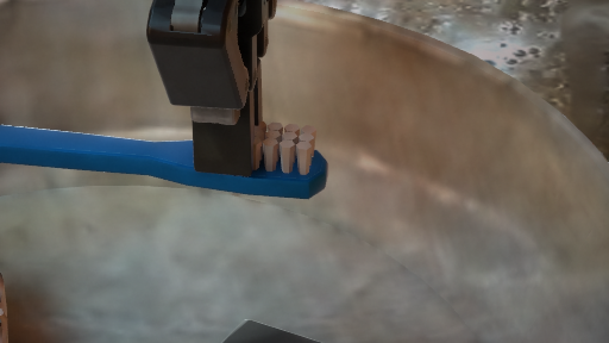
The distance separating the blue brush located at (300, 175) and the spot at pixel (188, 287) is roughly 0.068 m.
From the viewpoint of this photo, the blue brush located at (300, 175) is 0.748 m away.
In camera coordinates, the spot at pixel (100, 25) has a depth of 0.824 m.
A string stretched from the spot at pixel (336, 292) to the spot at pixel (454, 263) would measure 0.047 m.
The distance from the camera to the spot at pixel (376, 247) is 0.803 m.
